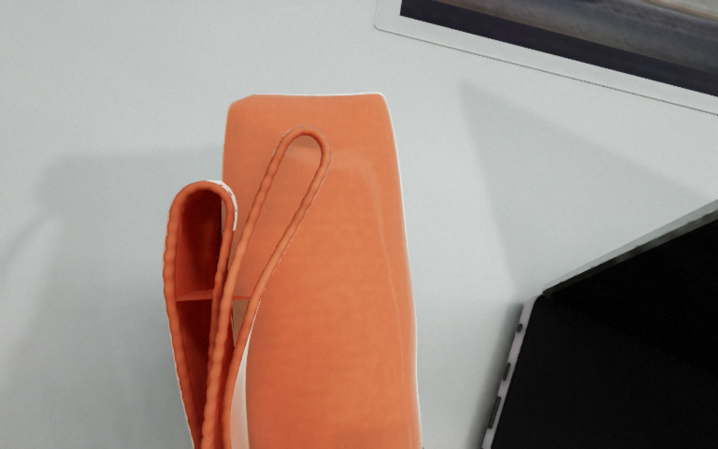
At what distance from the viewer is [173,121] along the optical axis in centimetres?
23.2

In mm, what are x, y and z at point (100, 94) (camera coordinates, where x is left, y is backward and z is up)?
(131, -229, 65)

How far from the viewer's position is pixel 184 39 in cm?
24.5

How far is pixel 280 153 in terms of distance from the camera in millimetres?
94

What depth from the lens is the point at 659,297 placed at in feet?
0.609

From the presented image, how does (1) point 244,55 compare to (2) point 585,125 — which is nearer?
(1) point 244,55

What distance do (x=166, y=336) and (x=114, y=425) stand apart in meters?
0.041

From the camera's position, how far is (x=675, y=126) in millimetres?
284

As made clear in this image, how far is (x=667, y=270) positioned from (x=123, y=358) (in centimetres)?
22.5

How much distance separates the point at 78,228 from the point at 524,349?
0.215 meters

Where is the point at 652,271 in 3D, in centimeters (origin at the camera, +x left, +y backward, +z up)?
(-11.2, -17.3, -1.8)

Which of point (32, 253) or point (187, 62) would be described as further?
point (187, 62)

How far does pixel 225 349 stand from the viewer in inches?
3.97

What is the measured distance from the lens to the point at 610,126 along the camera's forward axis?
0.276 metres

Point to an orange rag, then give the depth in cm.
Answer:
(311, 288), 9.3 cm

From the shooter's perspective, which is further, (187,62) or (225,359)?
(187,62)

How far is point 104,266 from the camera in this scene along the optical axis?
0.685 feet

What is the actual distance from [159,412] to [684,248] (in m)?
0.216
